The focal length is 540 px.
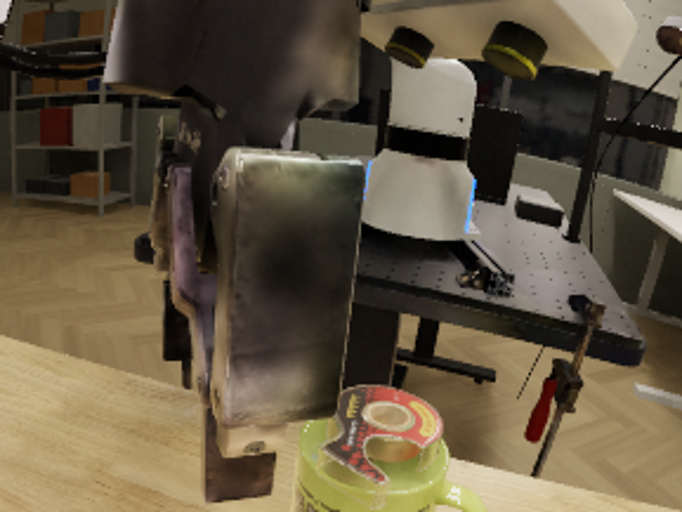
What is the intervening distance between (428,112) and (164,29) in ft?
1.908

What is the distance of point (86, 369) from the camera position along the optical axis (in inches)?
19.55

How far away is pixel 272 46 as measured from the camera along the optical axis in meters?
0.124

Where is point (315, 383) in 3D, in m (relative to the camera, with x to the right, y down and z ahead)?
(-0.006, 0.027, 0.113)

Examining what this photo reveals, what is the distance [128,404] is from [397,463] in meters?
0.285

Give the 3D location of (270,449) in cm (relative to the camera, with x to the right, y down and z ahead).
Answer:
(-1.9, 5.0, 13.3)

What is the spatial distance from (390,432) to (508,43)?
0.196 metres

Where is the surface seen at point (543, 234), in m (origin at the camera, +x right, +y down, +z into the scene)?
(0.398, -0.053, 1.027)

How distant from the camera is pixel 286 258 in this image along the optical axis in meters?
0.105

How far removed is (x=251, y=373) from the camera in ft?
0.349

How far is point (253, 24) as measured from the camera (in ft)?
0.400

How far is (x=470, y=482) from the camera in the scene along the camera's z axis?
1.312 ft

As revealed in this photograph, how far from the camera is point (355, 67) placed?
5.85 inches

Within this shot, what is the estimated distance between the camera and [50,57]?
0.684ft

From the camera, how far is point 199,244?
14.9 cm

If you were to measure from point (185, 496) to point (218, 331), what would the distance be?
0.294 metres

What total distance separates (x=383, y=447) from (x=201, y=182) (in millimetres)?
178
